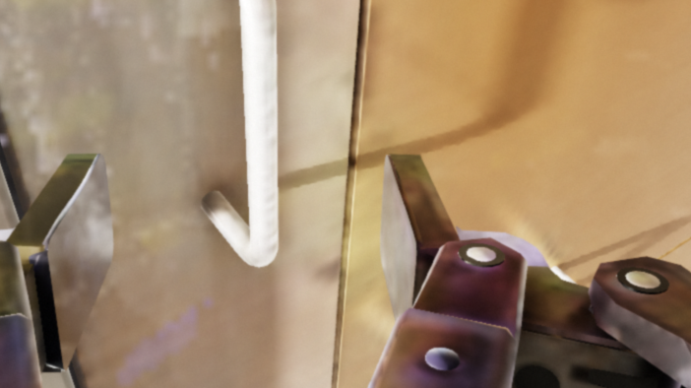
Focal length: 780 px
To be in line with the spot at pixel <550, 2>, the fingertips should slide 0.105 m to the right.
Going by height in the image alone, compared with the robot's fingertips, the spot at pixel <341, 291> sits lower.
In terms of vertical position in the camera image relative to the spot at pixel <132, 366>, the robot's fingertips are further up.
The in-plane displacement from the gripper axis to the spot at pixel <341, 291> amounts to 0.031 m to the right and 0.114 m down.
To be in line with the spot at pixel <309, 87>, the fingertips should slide 0.015 m to the right.
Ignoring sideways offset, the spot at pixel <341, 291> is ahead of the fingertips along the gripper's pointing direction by 0.149 m.
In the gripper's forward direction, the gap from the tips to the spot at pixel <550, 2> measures 0.152 m.
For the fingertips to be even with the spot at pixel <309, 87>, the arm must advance 0.095 m.
